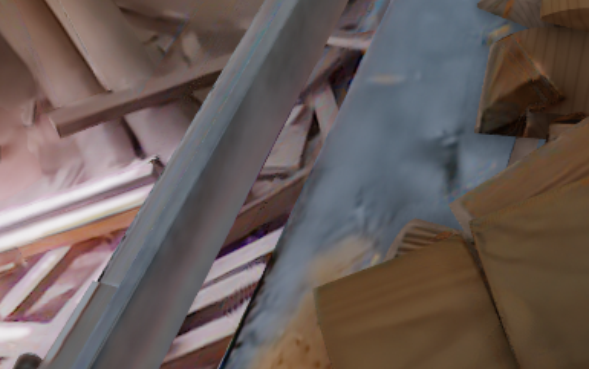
Query: Distance to pixel (x=398, y=88) exceeds distance to pixel (x=239, y=354) by how much (mm)?
Result: roughly 137 mm
Query: Distance to pixel (x=343, y=173) exceeds distance to pixel (x=493, y=357) by how much (mm)?
Result: roughly 171 mm
Query: what is distance between pixel (x=398, y=88) and pixel (x=493, y=357)
In mm, please.
Result: roughly 289 mm
Query: Let me know the depth of pixel (x=400, y=156). In mm, please.
Result: roughly 715 mm
Query: Does pixel (x=504, y=129) fall at a range of less than 1000 mm from the camera?
Result: yes
